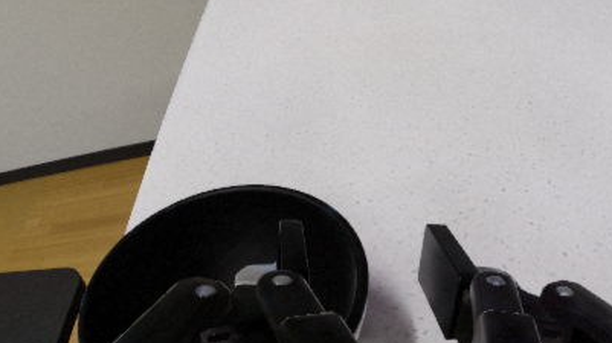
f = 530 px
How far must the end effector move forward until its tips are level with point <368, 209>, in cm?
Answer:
13.0 cm
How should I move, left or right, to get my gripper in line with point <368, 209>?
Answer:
right
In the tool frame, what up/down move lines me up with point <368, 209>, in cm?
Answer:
down: 3.8 cm
